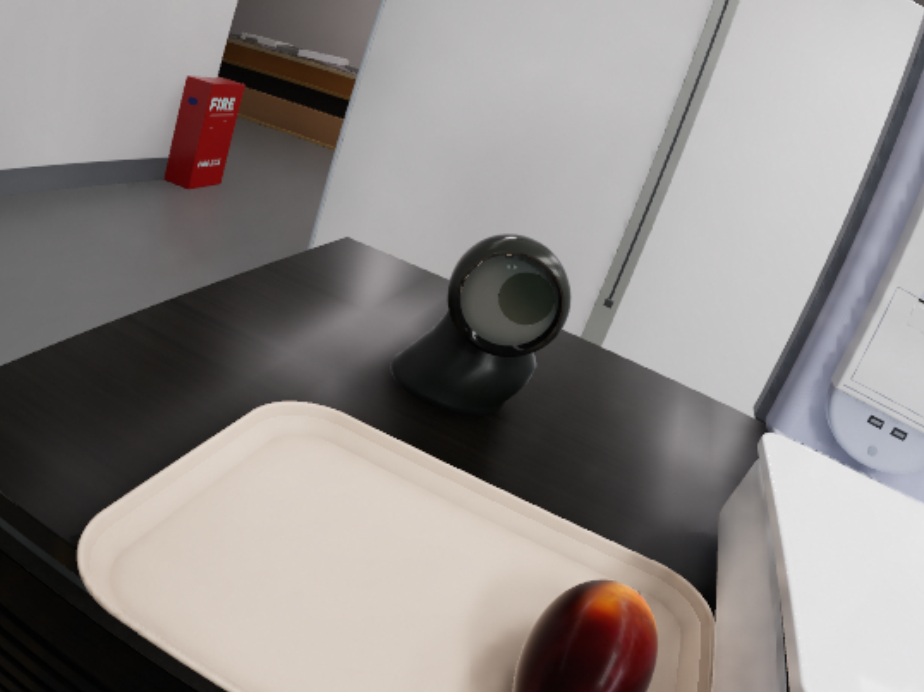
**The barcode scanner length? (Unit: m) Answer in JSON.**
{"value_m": 0.158}

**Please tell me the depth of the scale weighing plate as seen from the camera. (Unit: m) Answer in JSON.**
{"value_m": 0.295}

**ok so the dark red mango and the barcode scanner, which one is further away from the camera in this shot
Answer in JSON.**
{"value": "barcode scanner"}

